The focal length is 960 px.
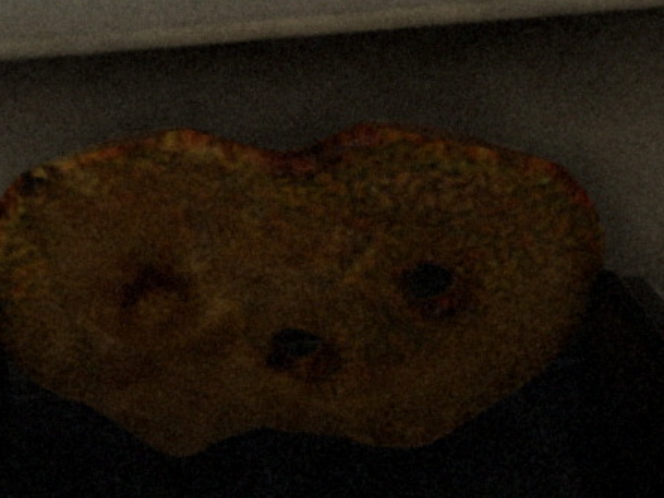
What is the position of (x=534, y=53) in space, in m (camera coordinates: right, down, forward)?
(0.022, -0.021, 0.104)

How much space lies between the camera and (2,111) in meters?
0.108

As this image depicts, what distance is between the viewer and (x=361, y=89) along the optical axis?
4.20 inches

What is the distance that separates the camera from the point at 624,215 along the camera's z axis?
0.116 meters

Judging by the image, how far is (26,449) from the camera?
124 millimetres

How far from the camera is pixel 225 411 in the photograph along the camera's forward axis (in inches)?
4.07

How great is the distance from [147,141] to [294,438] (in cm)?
5.5

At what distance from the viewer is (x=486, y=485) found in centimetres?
12.8

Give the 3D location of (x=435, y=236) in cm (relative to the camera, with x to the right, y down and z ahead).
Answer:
(1.0, -0.1, 9.0)

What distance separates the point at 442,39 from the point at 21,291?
5.1 centimetres

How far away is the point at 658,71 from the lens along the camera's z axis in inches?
4.16

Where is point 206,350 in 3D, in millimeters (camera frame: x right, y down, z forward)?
(-13, 10, 97)

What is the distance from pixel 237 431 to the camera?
0.107 m

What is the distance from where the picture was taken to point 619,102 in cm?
10.8
